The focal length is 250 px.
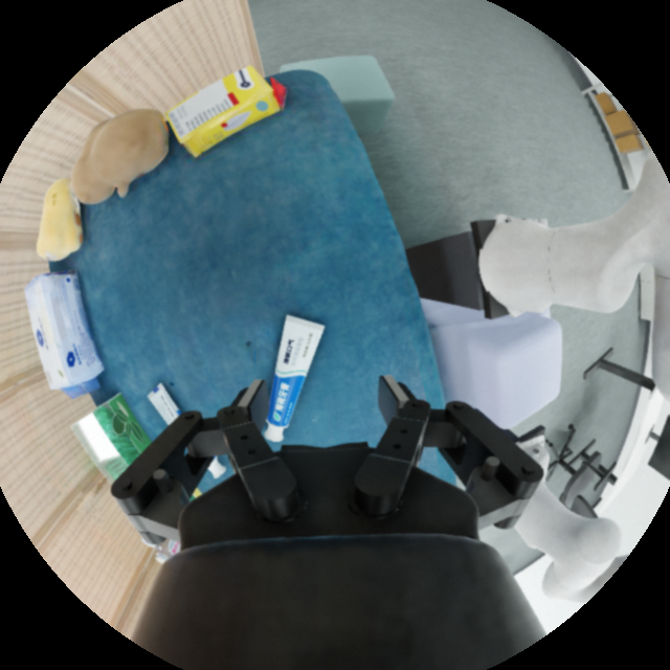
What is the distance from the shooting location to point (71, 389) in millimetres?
290

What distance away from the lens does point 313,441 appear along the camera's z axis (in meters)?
0.422

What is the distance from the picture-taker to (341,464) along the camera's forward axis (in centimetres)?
7.3

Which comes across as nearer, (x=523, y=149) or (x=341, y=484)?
(x=341, y=484)

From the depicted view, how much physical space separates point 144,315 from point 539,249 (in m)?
0.609

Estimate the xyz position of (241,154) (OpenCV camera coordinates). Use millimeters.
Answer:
(-148, -285, 310)

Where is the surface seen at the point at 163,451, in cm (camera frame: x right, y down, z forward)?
(-6.1, 4.2, 7.0)

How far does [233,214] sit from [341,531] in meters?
0.396

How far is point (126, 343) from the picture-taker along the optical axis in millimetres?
357

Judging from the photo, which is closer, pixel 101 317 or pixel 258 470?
pixel 258 470

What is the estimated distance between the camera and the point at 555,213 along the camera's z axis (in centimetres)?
109.7

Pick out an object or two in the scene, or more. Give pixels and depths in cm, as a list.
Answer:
- yellow package (239, 99): 24.7 cm
- toothpaste tube (286, 380): 36.6 cm

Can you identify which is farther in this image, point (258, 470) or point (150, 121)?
point (150, 121)

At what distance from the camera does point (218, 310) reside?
1.185 feet

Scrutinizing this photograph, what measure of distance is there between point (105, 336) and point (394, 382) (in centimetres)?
52.5

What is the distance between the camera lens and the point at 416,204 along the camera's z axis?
105.4 centimetres

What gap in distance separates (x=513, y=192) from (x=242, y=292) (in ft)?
5.179

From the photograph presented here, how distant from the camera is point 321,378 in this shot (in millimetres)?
397
